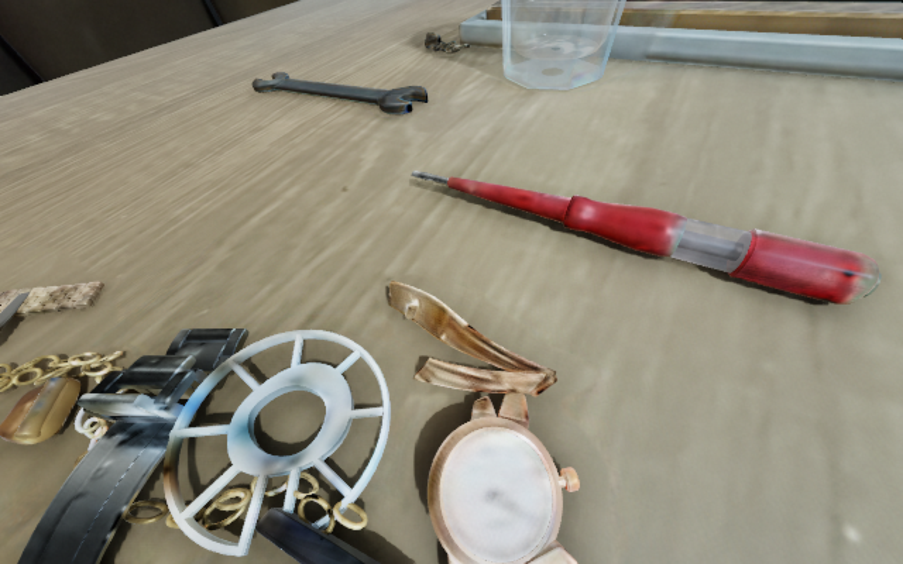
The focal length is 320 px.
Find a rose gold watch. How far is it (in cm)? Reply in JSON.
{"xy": [504, 509], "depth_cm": 5.5}
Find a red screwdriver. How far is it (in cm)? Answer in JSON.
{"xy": [843, 274], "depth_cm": 7.6}
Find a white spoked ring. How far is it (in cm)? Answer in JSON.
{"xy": [295, 379], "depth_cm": 7.5}
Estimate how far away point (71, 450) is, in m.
0.08
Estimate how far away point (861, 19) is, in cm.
16.0
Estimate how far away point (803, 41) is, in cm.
16.4
